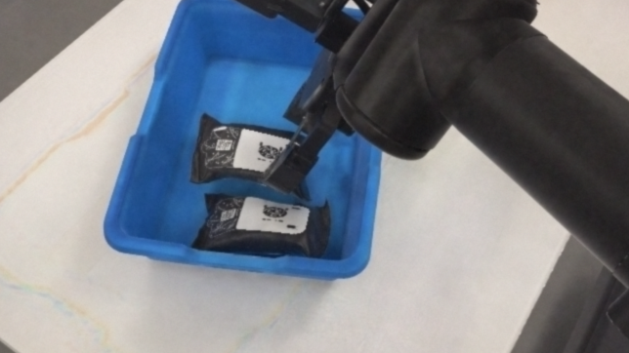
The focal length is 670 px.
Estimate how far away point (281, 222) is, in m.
0.623
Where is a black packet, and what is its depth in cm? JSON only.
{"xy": [283, 228], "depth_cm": 61.7}
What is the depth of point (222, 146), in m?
0.673
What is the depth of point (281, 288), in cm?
64.9
